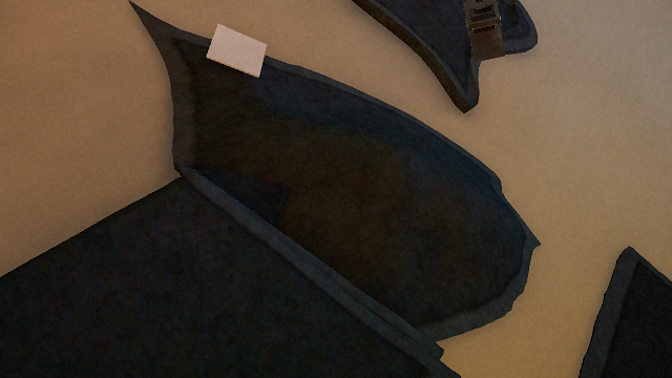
Checking the surface at (550,43) against the surface at (490,306), the farther from the camera turns out to be the surface at (550,43).
The surface at (490,306) lies at a distance from the surface at (550,43) of about 355 millimetres.
Comparing how far the surface at (167,219) and the surface at (151,154) are from the camera, the farther is the surface at (151,154).
